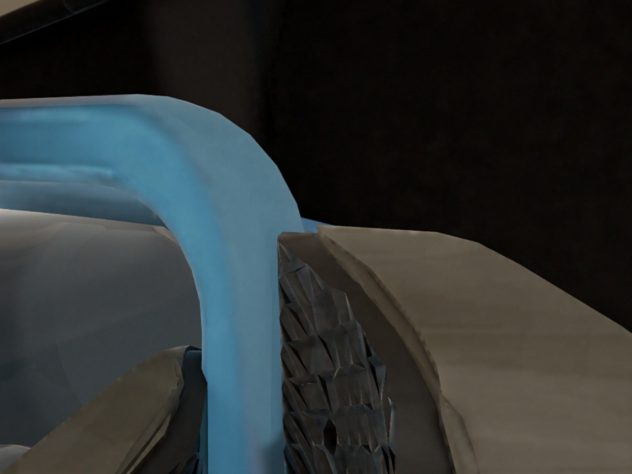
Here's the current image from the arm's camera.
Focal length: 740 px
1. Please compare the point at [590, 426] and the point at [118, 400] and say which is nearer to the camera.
The point at [590, 426].
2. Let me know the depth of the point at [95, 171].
6.7 cm.
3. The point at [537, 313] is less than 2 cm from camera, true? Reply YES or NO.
NO.
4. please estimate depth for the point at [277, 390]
6.0 cm.
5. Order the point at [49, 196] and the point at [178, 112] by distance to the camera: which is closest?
The point at [178, 112].
